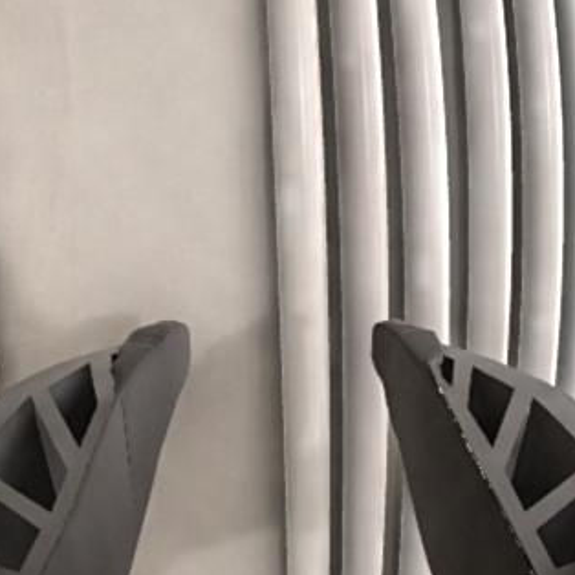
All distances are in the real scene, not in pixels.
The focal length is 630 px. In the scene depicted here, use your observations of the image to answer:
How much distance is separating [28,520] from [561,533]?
57mm

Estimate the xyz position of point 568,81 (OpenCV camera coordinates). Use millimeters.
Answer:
(84, -61, 166)

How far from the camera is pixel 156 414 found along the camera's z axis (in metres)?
0.098

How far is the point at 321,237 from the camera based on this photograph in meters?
0.150

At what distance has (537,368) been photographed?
0.175m

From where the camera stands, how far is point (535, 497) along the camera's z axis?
0.077 m

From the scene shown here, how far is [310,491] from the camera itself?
0.523ft

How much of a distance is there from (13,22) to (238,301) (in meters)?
0.090

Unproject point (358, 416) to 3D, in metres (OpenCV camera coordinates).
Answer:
(0.019, 0.034, 0.161)

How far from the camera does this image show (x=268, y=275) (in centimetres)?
15.9

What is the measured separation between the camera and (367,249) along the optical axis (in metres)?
0.153

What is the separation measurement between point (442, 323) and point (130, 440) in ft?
0.332

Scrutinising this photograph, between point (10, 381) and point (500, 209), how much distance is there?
0.136 metres

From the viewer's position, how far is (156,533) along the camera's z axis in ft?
0.533

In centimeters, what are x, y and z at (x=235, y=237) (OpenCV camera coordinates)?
(-1.3, -1.3, 15.5)

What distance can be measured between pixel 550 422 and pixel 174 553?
0.416ft

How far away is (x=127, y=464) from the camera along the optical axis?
81 millimetres
